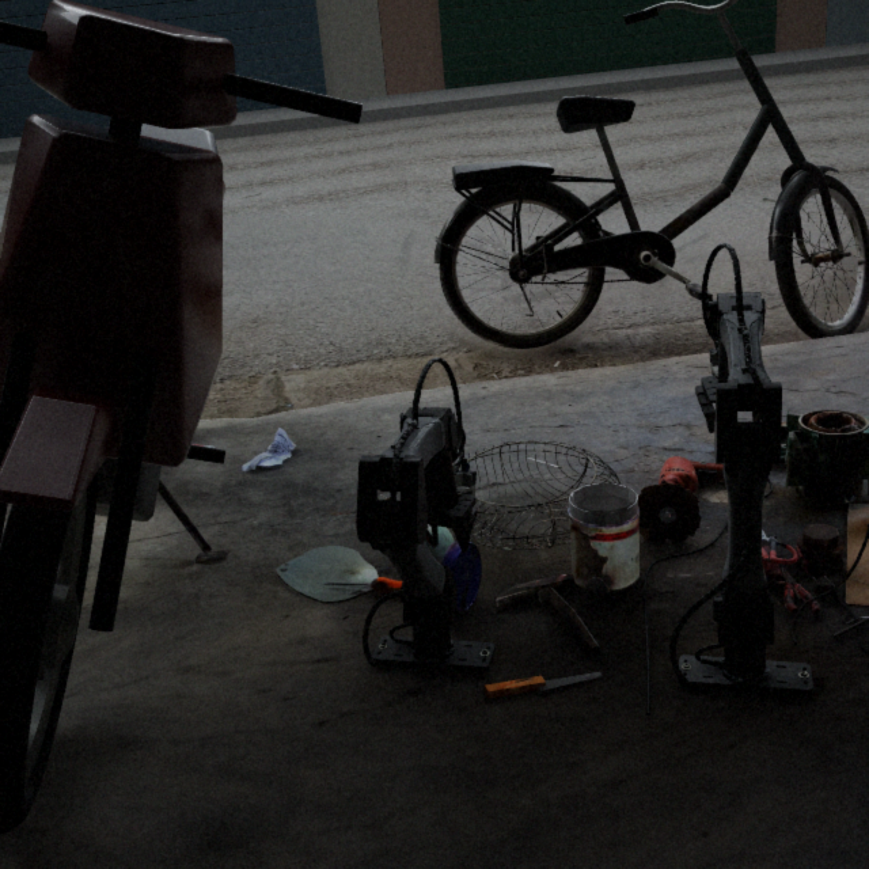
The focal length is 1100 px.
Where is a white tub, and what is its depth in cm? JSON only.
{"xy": [613, 507], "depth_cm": 203.8}
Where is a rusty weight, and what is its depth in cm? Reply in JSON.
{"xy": [827, 550], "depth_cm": 196.1}
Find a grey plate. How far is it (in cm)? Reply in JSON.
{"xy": [300, 570], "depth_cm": 214.1}
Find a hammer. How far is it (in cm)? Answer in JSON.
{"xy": [561, 608], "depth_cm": 190.7}
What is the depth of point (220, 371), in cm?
345.3
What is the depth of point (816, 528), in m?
1.991
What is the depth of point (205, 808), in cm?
154.9
